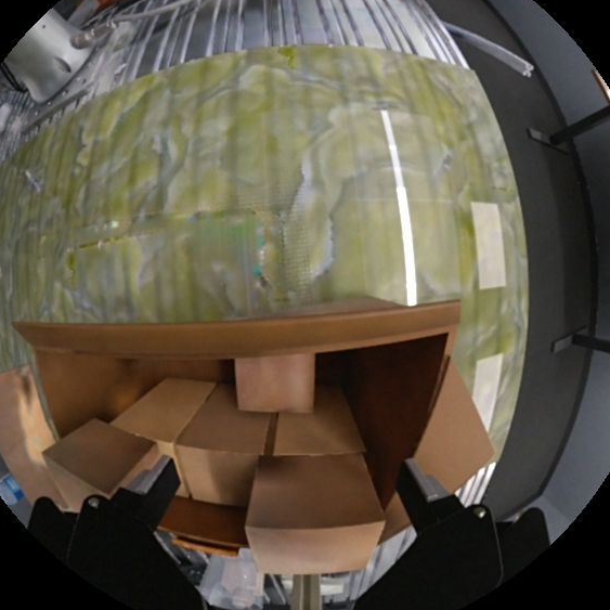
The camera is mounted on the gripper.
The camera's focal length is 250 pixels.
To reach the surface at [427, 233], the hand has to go right.
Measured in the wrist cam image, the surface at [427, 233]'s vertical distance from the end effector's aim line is 128 mm up.
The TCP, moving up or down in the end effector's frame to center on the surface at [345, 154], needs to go 206 mm up.
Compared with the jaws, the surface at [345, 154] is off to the right.
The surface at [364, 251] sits 230 mm from the camera.
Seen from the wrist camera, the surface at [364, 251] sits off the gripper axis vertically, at 107 mm up.
